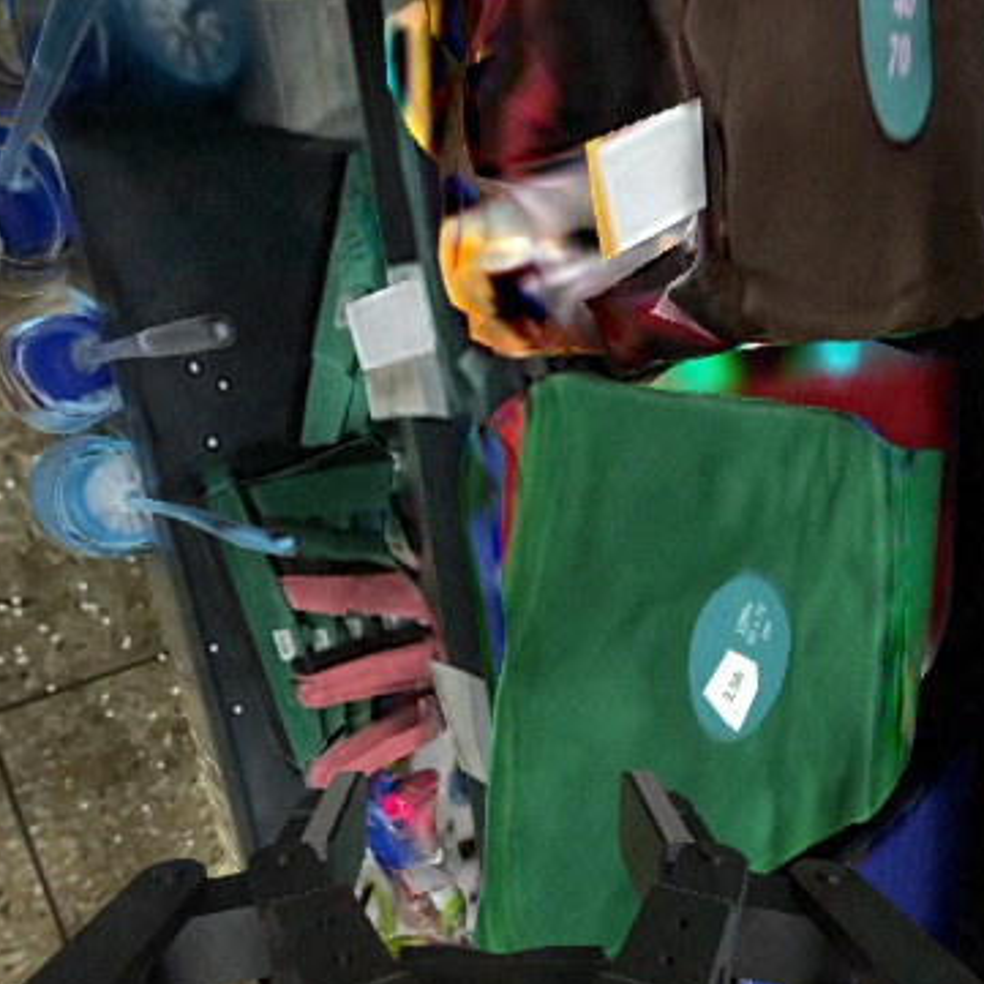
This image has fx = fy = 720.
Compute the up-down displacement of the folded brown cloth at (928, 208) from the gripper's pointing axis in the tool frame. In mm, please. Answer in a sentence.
In the gripper frame, the vertical correction needed to align with the folded brown cloth at (928, 208) is 189mm up.
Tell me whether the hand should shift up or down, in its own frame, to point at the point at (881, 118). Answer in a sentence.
In the end effector's frame, the vertical direction toward the point at (881, 118) is up.
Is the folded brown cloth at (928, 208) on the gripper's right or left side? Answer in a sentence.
In this image, the folded brown cloth at (928, 208) sits on the gripper's right.
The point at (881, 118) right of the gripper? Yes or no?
Yes
